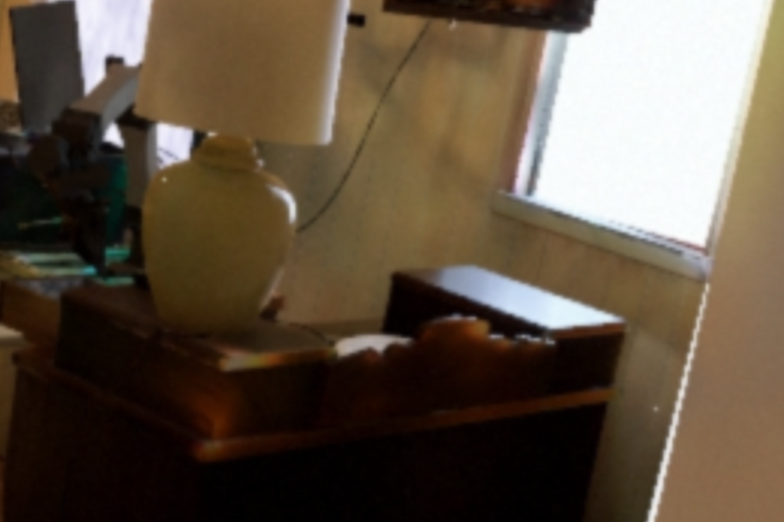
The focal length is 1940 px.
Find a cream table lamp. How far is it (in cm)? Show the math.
Location: (218, 288)
Edges: (142, 233), (294, 233)
Size in the image = 294 − 142 = 152 px
Actual size ≈ 22.3 cm
Depth = focal length × actual size ÷ size in the image = 1940 × 22.3 ÷ 152 = 284.6 cm
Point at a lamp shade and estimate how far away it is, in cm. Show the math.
Location: (266, 58)
Edges: (148, 21), (340, 52)
Size in the image = √((340 − 148)² + (52 − 21)²) = 194 px
Actual size ≈ 27.7 cm
Depth = focal length × actual size ÷ size in the image = 1940 × 27.7 ÷ 194 = 277.0 cm
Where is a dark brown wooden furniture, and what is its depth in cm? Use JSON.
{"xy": [284, 381], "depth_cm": 286.4}
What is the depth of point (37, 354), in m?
3.06
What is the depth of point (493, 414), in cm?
323.4
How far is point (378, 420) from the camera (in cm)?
302.9
